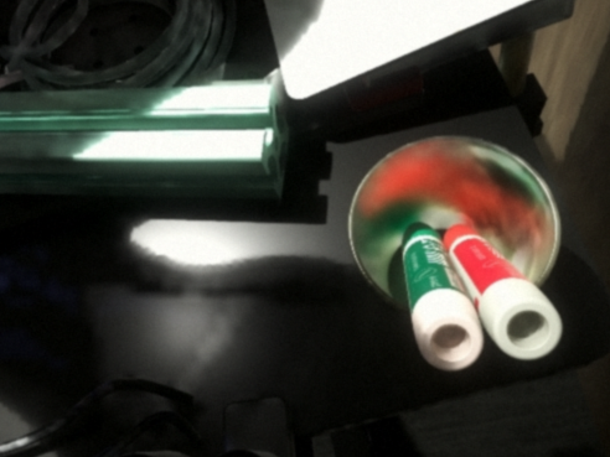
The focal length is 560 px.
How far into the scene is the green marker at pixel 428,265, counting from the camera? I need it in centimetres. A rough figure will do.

18 centimetres

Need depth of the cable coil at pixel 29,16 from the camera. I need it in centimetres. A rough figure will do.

33 centimetres

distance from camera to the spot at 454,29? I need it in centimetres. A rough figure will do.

25 centimetres

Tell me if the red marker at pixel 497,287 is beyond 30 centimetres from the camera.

no

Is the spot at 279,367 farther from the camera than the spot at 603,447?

no

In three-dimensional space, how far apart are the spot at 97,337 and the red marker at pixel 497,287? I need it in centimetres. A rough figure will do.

20 centimetres

